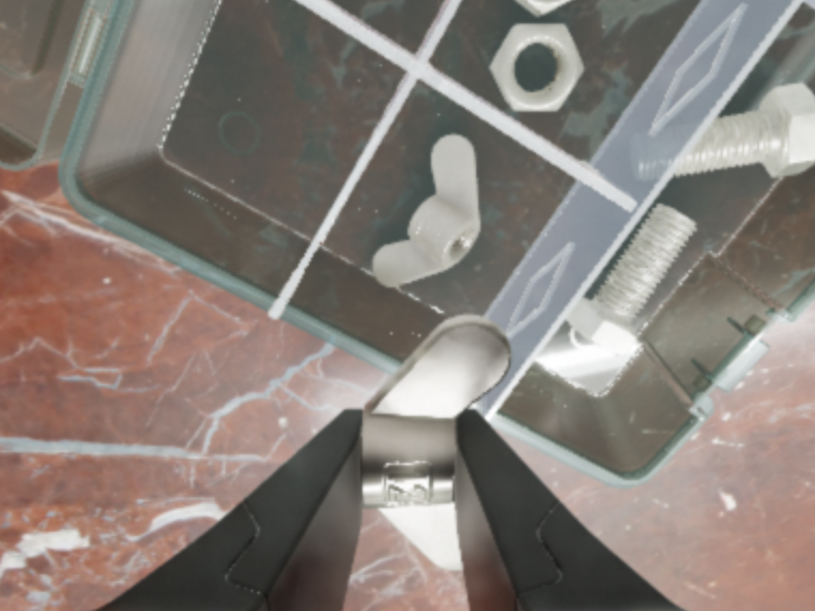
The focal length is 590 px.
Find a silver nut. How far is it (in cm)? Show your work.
Position in the image: (500, 67)
Opposite edges: (489, 67), (582, 67)
Size in pixels = 582 − 489 = 93 px
True size ≈ 2.7 cm
Distance = focal length × true size / size in pixels = 590 × 2.7 / 93 = 17.1 cm
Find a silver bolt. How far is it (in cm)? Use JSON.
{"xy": [766, 131], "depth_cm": 17.0}
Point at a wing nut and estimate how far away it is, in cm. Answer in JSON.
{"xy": [404, 485], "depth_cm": 9.8}
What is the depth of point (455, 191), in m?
0.184
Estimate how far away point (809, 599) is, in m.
0.275
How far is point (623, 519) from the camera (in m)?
0.256
